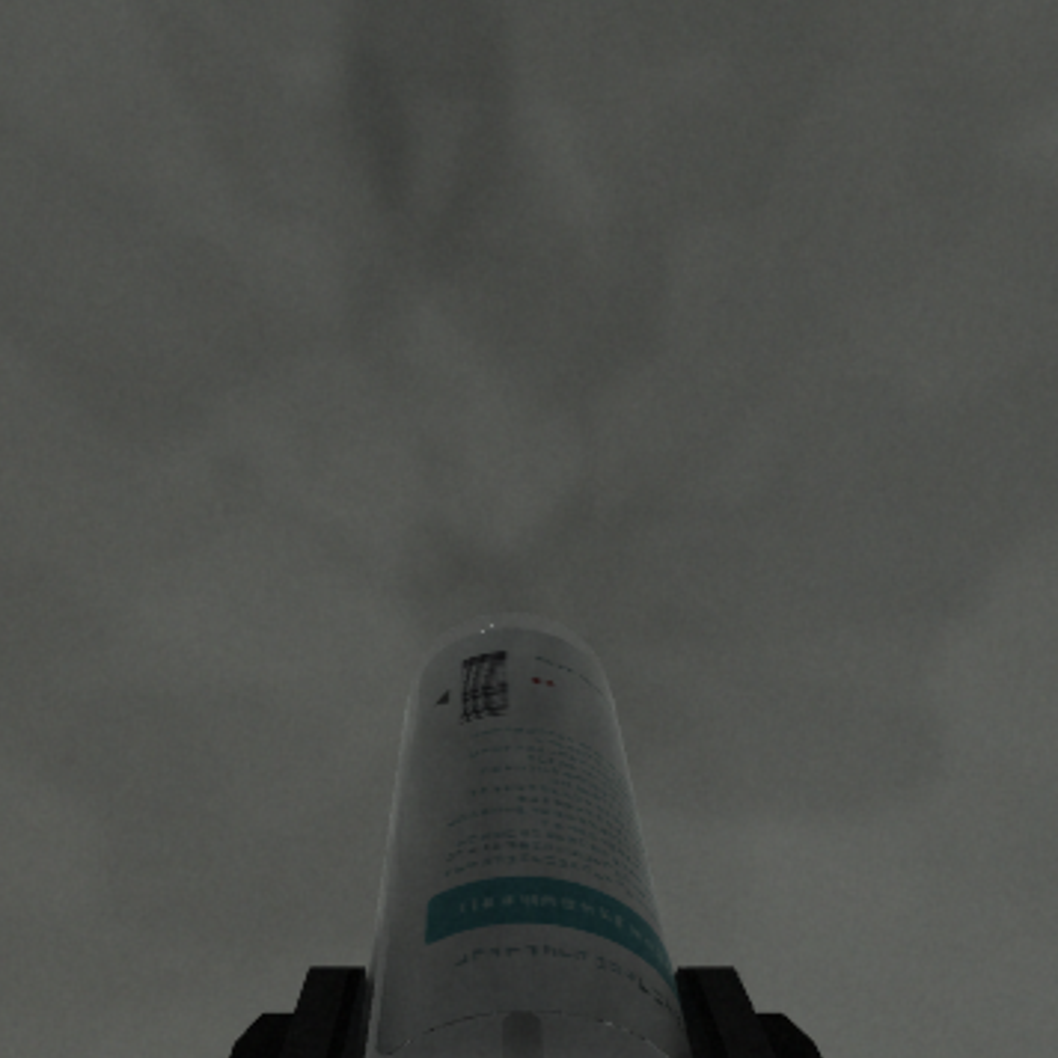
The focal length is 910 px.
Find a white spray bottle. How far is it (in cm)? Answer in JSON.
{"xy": [536, 1032], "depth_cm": 9.2}
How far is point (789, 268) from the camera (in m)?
0.190
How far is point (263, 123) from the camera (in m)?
0.179
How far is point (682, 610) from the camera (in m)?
0.221
